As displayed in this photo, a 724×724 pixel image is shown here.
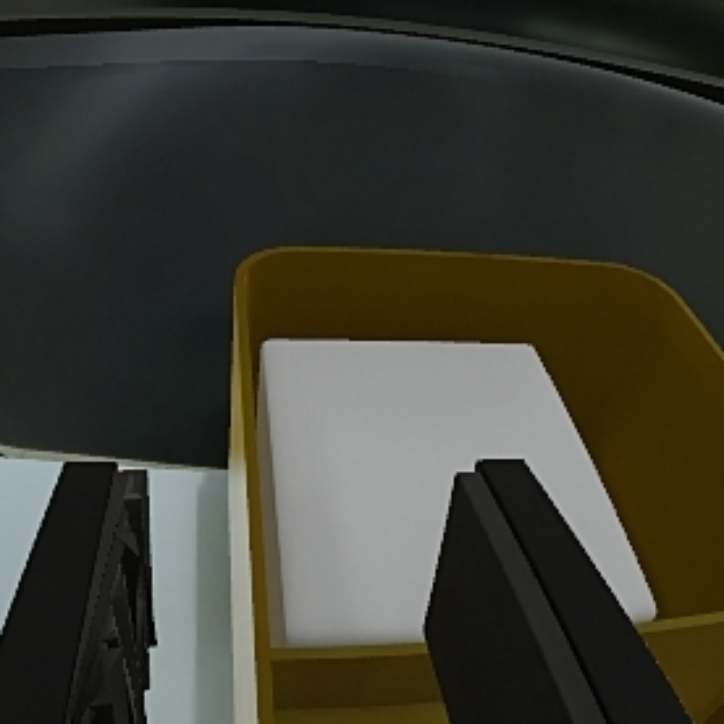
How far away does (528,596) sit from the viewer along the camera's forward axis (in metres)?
0.07

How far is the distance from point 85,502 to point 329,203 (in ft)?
1.35

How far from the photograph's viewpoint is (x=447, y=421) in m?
0.19

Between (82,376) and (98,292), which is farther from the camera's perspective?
(82,376)

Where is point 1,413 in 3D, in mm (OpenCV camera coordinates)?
(-290, 40, 557)

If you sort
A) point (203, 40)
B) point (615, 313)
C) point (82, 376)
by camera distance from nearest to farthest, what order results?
point (615, 313), point (203, 40), point (82, 376)

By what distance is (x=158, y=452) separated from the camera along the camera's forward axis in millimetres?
574

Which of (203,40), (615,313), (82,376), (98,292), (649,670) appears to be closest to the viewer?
(649,670)

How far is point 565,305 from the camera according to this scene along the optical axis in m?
0.24

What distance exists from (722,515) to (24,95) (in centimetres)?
45.1

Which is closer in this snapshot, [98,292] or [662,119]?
[662,119]

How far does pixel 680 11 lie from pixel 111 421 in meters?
0.50

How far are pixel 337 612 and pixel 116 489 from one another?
3.00 inches

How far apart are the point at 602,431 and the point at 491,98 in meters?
0.26

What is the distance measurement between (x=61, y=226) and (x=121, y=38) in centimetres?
13.6

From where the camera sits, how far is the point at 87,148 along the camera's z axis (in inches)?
17.78

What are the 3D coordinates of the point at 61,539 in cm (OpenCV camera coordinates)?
(-3.0, 1.8, 7.0)

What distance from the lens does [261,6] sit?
420mm

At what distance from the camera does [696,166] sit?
1.524 ft

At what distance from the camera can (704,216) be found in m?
0.48

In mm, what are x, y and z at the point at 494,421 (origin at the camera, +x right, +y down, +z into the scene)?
(35, 15, 196)

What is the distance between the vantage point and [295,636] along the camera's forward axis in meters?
0.14
